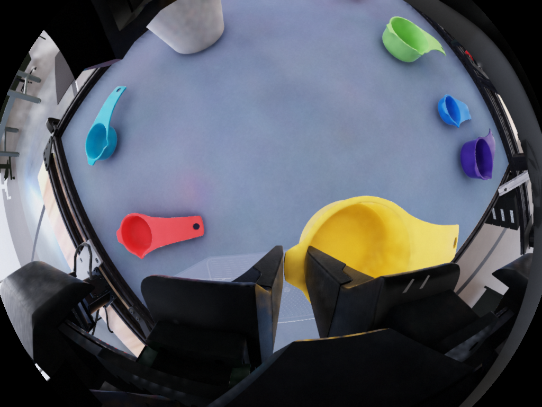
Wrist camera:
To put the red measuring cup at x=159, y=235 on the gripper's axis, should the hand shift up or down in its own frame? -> down
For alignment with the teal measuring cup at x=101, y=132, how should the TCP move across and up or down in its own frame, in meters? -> left by 0.317, up by 0.118
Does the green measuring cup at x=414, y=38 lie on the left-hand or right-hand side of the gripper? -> right
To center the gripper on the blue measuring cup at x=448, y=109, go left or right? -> right
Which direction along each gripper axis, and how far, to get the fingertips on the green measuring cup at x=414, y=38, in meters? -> right by 0.236, up by 0.292, forward by 0.166
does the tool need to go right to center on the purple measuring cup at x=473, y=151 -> Yes
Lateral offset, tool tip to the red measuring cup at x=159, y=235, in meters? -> left by 0.167
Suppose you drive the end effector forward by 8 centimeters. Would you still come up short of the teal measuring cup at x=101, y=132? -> Yes
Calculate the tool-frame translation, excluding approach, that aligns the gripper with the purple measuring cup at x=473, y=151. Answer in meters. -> right by 0.315, up by 0.092
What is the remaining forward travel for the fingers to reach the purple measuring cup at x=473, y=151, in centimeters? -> 11.8
